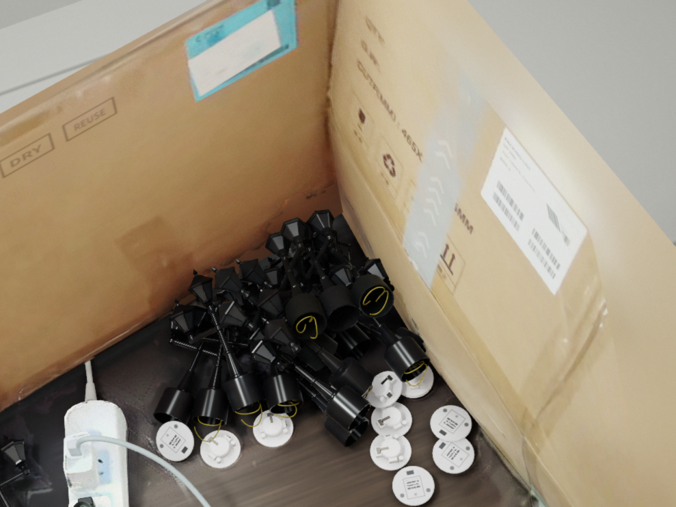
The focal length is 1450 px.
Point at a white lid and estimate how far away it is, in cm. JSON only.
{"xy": [223, 457], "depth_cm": 138.0}
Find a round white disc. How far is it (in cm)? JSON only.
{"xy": [408, 484], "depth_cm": 134.6}
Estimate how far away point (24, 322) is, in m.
1.310
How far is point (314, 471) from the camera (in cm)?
137.0
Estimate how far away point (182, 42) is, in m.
1.120
